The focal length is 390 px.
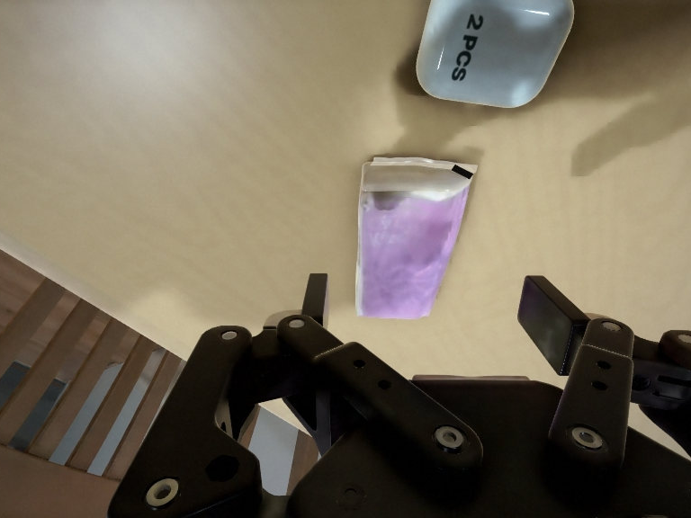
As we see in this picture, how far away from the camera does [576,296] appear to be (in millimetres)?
277

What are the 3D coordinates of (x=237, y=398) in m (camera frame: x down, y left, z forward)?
(0.040, 0.031, 0.111)

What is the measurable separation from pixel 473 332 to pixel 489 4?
0.778 feet

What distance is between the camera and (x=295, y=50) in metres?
0.164

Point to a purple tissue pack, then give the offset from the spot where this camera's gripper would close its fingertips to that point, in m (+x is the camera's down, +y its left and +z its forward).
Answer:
(399,272), offset (-0.003, 0.001, 0.058)

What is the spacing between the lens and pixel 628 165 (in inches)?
7.86

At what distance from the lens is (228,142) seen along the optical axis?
0.638 ft

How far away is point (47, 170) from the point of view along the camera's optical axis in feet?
0.682

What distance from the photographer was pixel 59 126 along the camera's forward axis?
0.190m

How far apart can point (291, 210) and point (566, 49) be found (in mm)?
151

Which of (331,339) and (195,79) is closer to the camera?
(331,339)

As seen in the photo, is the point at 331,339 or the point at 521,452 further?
the point at 331,339

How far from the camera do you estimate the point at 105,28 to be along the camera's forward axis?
159 mm

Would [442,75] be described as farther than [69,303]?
No

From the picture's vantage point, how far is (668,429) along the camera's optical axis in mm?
110

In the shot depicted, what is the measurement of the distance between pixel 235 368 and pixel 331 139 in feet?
0.420

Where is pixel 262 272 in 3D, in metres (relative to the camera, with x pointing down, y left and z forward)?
(0.009, 0.056, 0.263)

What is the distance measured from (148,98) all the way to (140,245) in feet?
0.332
